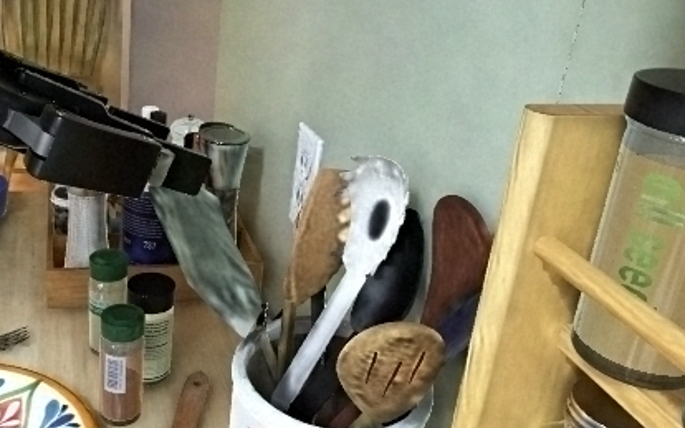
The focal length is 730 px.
[request] Which is at less depth: the white pasta server @ x=369, y=242 or the surface at x=480, y=134?
[reply] The surface at x=480, y=134
[request] Which is at less depth: the surface at x=278, y=199 or the surface at x=318, y=278?
[reply] The surface at x=318, y=278
[request] Which is at less depth: the surface at x=470, y=19 or the surface at x=558, y=35?
[reply] The surface at x=558, y=35
[request] Which is at less depth: the surface at x=326, y=334 or the surface at x=584, y=106?
[reply] The surface at x=584, y=106
[request] Tell me the distance between the white pasta server @ x=369, y=242 and the surface at x=278, y=199.
[reply] 34.0 centimeters
[request] Distance between the surface at x=480, y=134 and the surface at x=318, y=278 please
[reply] 16.4 centimeters
